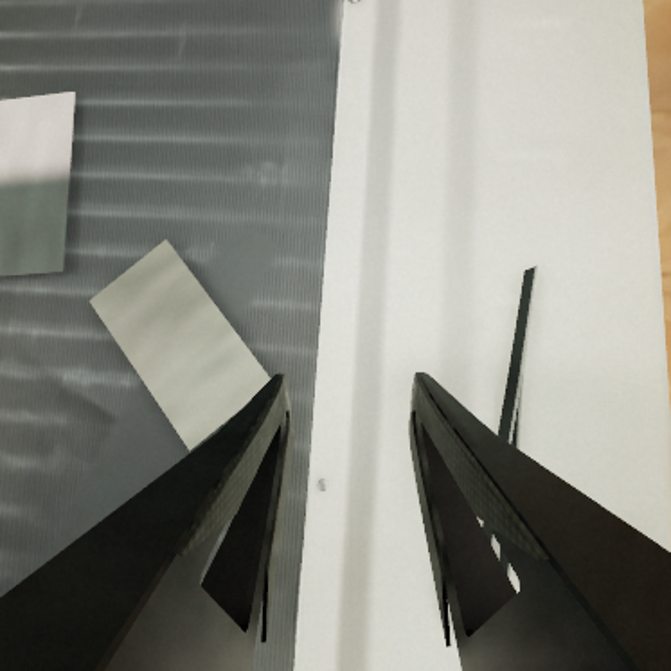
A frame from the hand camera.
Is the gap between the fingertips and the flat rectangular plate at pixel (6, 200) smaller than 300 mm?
Yes.

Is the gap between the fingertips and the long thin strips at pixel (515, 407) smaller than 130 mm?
Yes.

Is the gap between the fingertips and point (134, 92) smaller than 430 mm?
Yes.

